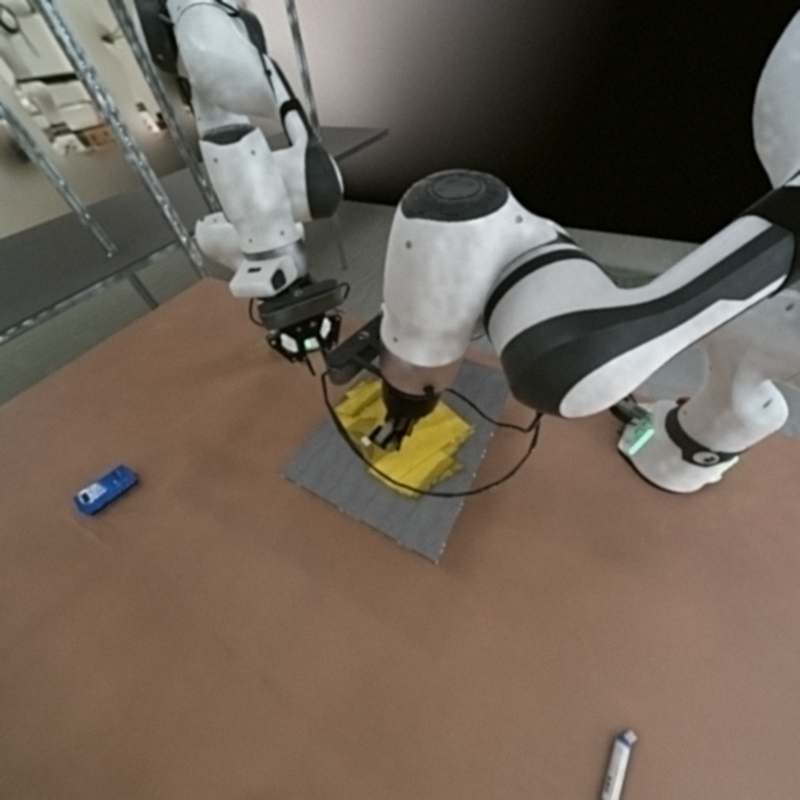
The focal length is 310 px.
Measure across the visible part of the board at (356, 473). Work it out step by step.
Real size: about 35.8 cm
Edges: (303, 443), (451, 529)
Size in the image = sqrt((451 - 303)^2 + (529 - 443)^2) = 171 px
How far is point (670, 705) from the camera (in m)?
0.467
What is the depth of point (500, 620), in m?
0.544
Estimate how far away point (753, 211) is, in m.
0.173
